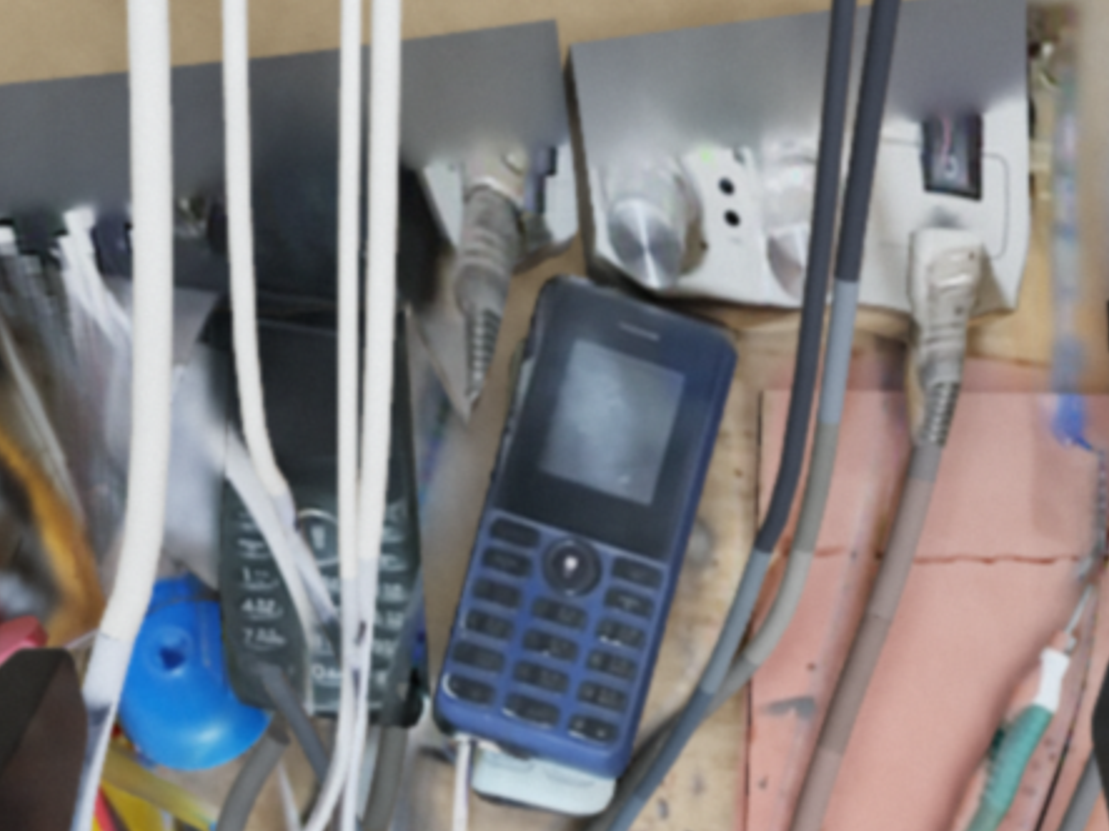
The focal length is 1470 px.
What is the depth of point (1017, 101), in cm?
39.8
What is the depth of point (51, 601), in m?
0.354
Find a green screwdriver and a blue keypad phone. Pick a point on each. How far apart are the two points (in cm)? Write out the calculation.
Green screwdriver: pixel (990, 799), depth: about 37.8 cm
Blue keypad phone: pixel (617, 496), depth: about 37.2 cm
Gap in the image plane: about 12.4 cm
Depth gap = 37.8 - 37.2 = 0.6 cm
Distance = sqrt(gap in the image plane^2 + depth gap^2) = sqrt(12.4^2 + 0.6^2) = 12.4 cm
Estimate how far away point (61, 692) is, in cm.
11.9
